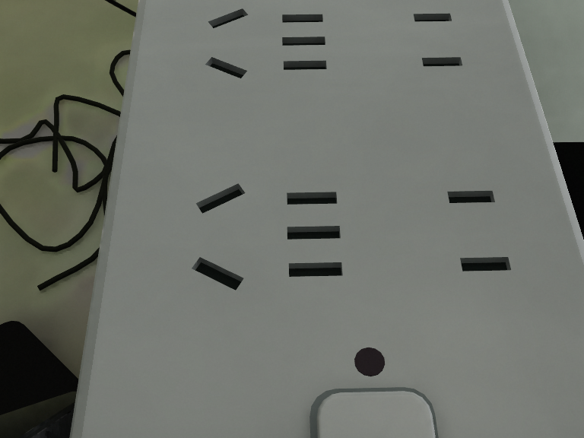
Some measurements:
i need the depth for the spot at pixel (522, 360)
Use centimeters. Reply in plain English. The estimated depth of the spot at pixel (522, 360) from the camera is 8.7 centimeters.
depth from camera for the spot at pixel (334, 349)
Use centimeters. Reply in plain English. In camera coordinates, the spot at pixel (334, 349) has a depth of 8.8 centimeters.
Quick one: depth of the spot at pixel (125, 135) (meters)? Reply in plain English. The camera sees the spot at pixel (125, 135) at a depth of 0.108 meters.
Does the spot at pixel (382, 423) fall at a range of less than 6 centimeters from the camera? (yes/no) no
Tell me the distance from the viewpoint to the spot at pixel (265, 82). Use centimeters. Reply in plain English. Along the camera's viewing axis, the spot at pixel (265, 82) is 11.5 centimeters out.
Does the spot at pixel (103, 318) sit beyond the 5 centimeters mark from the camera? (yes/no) yes
